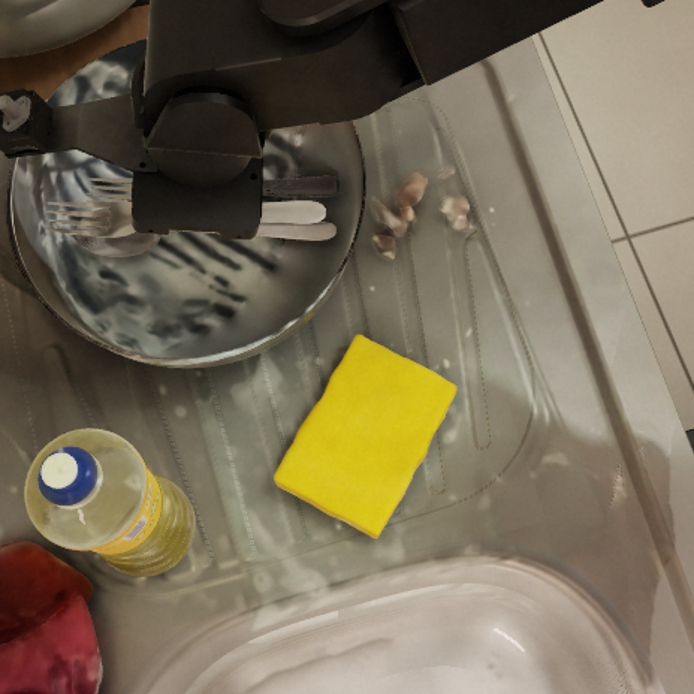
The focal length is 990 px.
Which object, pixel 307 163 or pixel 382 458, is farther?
pixel 307 163

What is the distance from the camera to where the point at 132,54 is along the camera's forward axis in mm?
679

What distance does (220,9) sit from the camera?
0.412 metres

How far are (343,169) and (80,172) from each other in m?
0.190

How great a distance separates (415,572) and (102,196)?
13.40 inches

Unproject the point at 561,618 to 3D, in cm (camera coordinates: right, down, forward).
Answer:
(14.8, 18.6, 69.1)

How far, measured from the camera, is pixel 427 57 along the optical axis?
0.420m

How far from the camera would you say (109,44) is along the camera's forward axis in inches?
30.88

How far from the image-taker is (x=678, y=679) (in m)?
0.623

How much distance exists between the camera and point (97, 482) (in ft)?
1.495

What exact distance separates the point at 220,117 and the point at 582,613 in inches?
16.28

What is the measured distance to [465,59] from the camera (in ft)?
1.415

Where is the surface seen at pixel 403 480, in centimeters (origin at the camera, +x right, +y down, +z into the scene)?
(3.6, 8.5, 63.8)

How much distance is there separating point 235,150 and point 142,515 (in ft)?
0.603

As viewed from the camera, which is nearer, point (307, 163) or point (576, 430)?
point (576, 430)

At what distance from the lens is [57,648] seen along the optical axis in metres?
0.599
